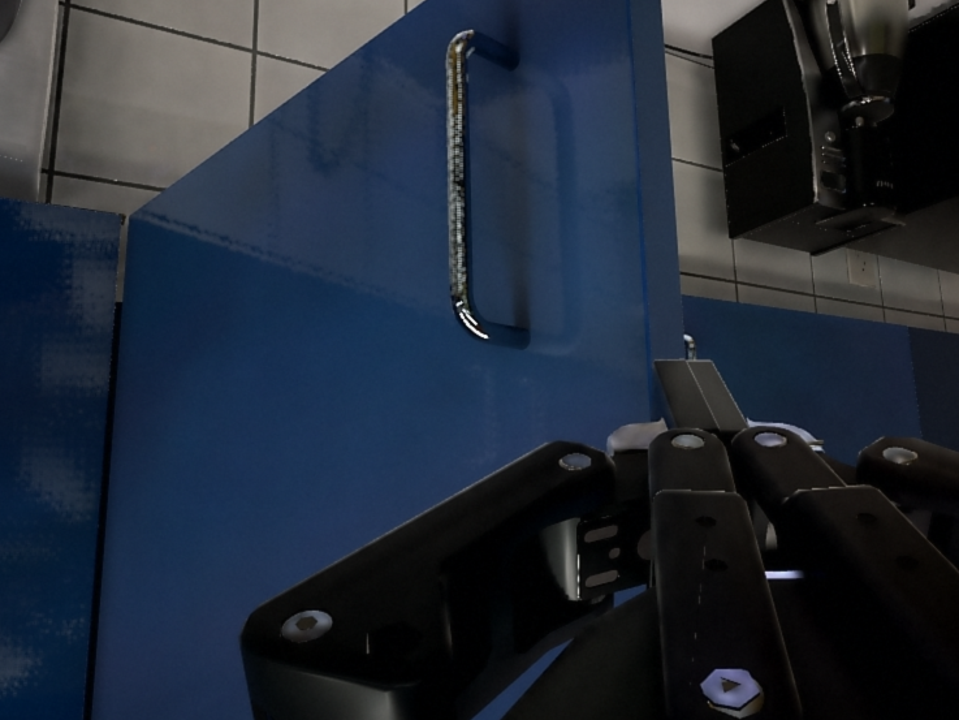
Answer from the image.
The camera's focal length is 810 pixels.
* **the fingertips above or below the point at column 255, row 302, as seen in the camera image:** below
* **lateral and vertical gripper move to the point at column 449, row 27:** left: 6.6 cm and up: 8.1 cm
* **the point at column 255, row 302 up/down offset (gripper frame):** down: 4.7 cm
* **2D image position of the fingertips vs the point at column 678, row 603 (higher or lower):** higher
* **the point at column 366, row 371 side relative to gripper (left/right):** left
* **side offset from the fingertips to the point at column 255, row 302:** left: 17.3 cm
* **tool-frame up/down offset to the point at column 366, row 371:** down: 5.1 cm
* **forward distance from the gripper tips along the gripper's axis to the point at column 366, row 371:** 14.9 cm
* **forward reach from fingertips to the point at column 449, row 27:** 18.4 cm
